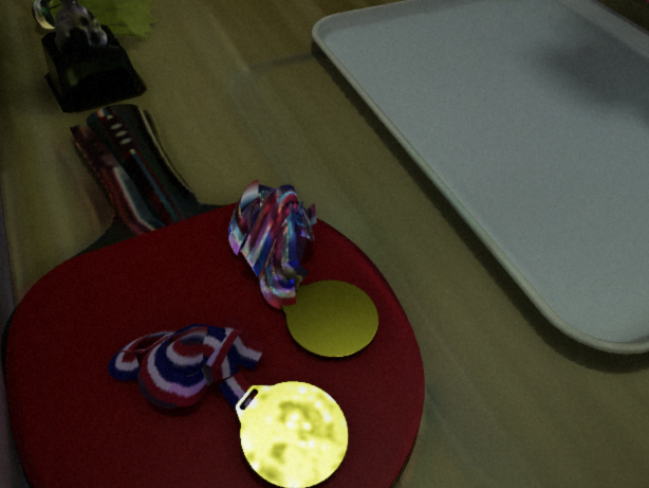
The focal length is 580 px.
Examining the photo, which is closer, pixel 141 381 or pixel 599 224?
pixel 141 381

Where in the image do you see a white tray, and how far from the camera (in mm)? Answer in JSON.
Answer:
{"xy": [543, 112], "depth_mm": 373}

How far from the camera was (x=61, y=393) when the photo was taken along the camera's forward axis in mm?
223

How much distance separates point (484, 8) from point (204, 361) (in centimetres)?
38.4

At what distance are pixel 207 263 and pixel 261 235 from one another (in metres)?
0.032

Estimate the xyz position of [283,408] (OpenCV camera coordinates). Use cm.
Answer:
(-1.5, 6.1, 21.6)

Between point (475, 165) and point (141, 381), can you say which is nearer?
point (141, 381)

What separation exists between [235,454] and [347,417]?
4.4cm

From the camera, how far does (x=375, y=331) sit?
0.243 m

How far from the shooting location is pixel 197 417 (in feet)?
0.717

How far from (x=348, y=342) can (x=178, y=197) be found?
0.389 feet

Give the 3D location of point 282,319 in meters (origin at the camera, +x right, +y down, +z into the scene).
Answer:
(-0.018, 0.032, 0.250)

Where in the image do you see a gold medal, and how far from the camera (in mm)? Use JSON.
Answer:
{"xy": [278, 217], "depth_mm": 256}

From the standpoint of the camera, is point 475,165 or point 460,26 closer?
point 475,165

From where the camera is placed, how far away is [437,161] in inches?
13.31

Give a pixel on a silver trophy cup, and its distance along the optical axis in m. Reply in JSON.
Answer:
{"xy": [77, 49], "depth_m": 0.352}

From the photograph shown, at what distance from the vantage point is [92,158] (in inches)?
12.74

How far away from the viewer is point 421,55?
0.418 metres

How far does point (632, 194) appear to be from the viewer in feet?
1.061

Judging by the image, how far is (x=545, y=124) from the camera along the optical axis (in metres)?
0.365
